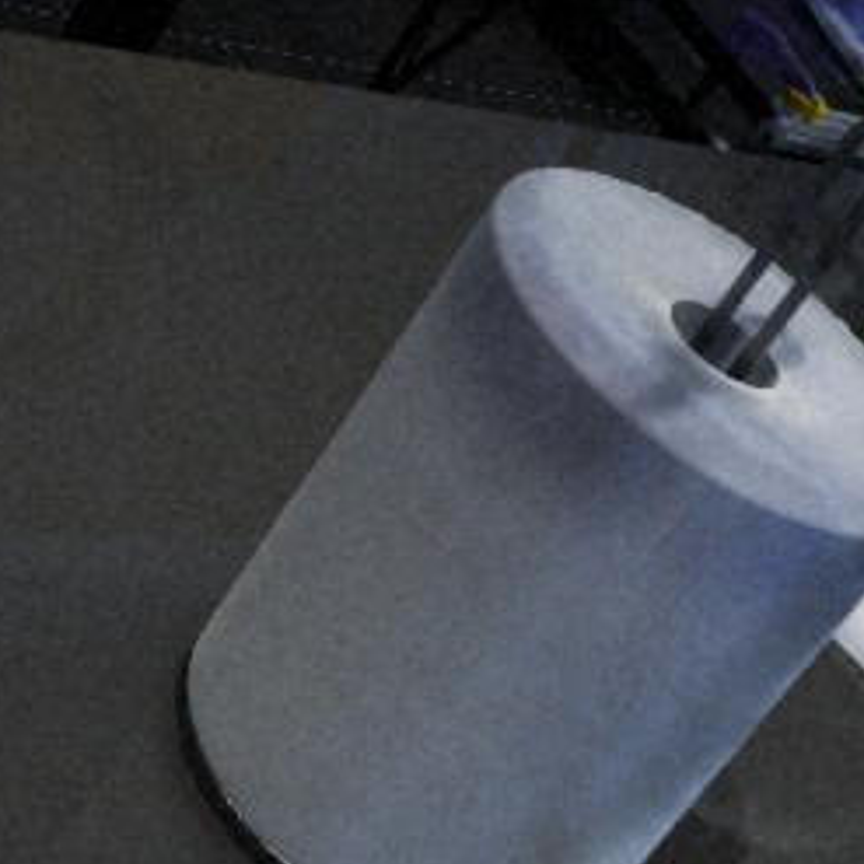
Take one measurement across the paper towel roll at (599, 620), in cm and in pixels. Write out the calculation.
Physical size: about 16.4 cm
Edge pixels: (350, 416), (744, 739)
Size in the image = sqrt((744 - 350)^2 + (739 - 416)^2) = 509 px
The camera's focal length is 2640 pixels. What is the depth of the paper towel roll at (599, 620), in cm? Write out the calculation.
Distance = focal length * physical size / size in the image = 2640 * 16.4 / 509 = 85.1 cm
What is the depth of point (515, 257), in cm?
79.7
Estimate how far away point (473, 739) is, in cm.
82.9
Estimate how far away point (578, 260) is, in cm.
82.3
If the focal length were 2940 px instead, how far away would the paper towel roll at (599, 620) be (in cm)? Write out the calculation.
Distance = focal length * physical size / size in the image = 2940 * 16.4 / 509 = 94.7 cm
